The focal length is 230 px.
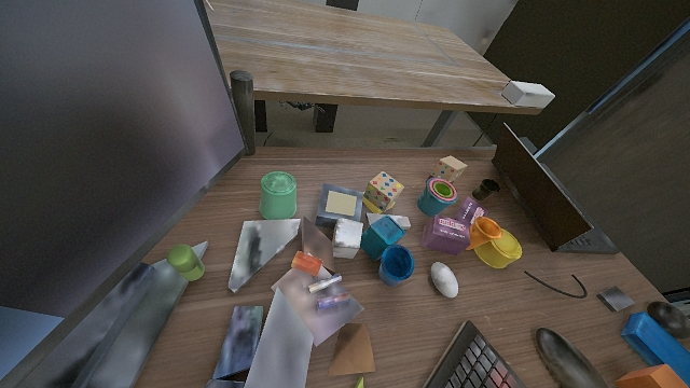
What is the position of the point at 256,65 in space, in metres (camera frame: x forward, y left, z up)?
(0.578, 0.220, 0.319)

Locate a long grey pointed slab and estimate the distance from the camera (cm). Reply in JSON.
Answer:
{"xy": [135, 356], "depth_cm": 31.5}

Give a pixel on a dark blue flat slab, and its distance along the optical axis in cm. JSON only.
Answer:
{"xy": [236, 355], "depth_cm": 32.5}

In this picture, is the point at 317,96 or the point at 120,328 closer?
the point at 120,328

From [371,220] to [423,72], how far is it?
21.72 inches

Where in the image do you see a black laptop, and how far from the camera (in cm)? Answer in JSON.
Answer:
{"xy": [564, 213], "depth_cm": 50.8}

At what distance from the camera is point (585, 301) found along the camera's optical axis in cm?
52.9

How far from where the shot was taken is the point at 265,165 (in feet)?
1.919

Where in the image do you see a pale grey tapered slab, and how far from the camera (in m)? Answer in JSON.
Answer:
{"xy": [276, 351], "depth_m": 0.281}

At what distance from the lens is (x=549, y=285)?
53.6cm

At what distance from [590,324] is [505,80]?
81.4 centimetres

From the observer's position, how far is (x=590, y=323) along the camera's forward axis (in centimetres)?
49.6

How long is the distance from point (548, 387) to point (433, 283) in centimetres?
23.8

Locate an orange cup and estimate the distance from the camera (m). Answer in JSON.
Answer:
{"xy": [477, 233], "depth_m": 0.499}

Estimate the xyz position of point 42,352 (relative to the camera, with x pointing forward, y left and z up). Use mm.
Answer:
(197, 255, -134)

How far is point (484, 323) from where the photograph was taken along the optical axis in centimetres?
45.1

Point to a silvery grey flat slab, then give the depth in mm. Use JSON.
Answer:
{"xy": [270, 240], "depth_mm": 455}

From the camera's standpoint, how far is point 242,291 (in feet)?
1.312

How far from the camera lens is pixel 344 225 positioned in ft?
1.489

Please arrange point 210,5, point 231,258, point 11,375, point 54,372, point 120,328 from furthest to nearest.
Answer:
1. point 210,5
2. point 231,258
3. point 120,328
4. point 54,372
5. point 11,375

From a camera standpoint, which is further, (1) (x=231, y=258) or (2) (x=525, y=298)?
(2) (x=525, y=298)

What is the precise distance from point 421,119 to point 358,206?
2075mm

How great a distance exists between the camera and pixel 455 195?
0.547 metres
